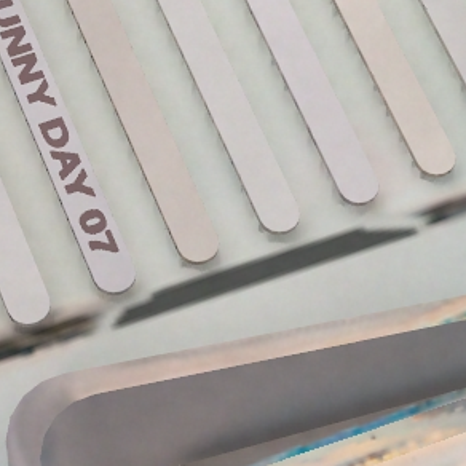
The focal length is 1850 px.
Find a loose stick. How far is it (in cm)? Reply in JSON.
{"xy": [244, 144], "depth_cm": 43.5}
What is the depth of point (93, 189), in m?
0.42
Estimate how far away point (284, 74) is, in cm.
44.5
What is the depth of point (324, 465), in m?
0.38
